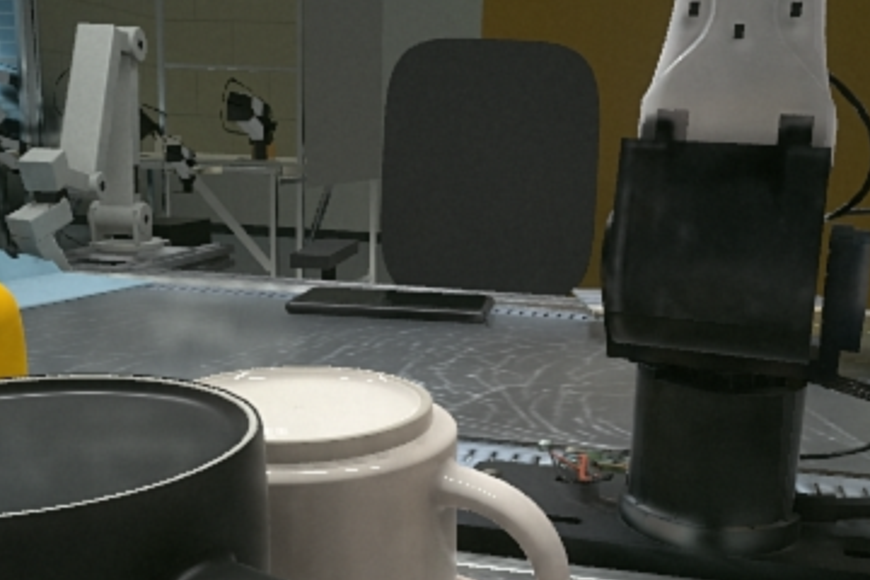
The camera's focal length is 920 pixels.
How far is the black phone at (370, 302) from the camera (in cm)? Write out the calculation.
Actual size ~ 16.2 cm
Endpoints: (292, 299), (490, 309)
Size in pixels = sqrt((490 - 292)**2 + (309 - 299)**2) = 198 px
Distance = focal length * actual size / size in pixels = 920 * 16.2 / 198 = 75.3 cm
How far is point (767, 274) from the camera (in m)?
0.293
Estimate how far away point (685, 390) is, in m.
0.329
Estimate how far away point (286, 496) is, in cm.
20.2
